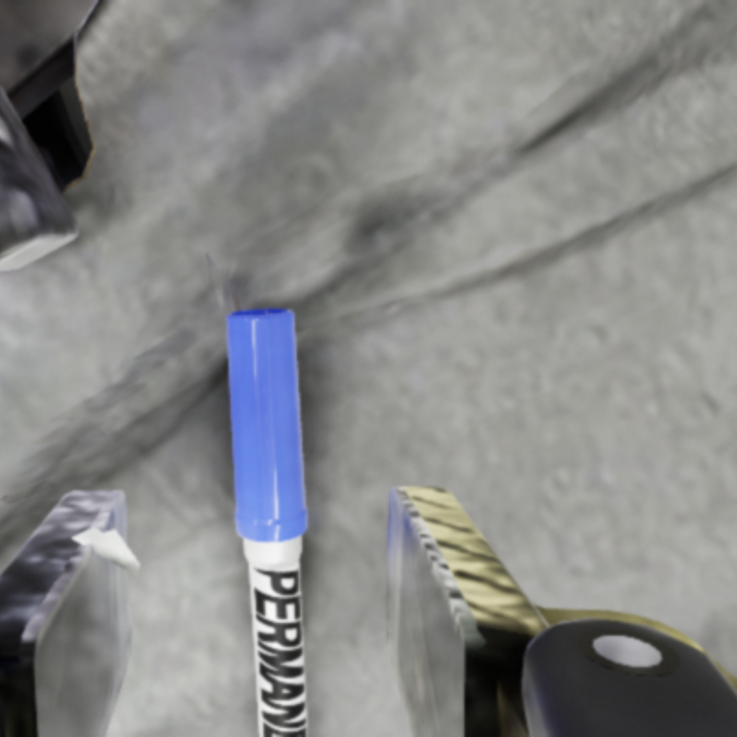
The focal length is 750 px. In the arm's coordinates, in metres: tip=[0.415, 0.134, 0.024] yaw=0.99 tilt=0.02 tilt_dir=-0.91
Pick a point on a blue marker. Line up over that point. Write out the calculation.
Blue marker: at (286, 721)
Where the gripper would land: (263, 448)
Offset right in the image ≈ 0.005 m
Offset up in the image ≈ -0.062 m
Image right, in the arm's axes = (cos(yaw), sin(yaw)) = (cos(0.99), sin(0.99)) = (0.549, 0.836)
Image up, in the arm's axes = (-sin(yaw), cos(yaw)) = (-0.836, 0.549)
Move = offset right × image right + offset up × image up = 0.005 × (0.549, 0.836) + (-0.062) × (-0.836, 0.549) = (0.055, -0.030) m
Target = tip + move = (0.415, 0.134) + (0.055, -0.030) = (0.470, 0.104) m
Length of the move = √(0.055² + (-0.030)²) = 0.063 m
Lined up already (within 0.02 m)? 0.063 ≥ 0.02, so no
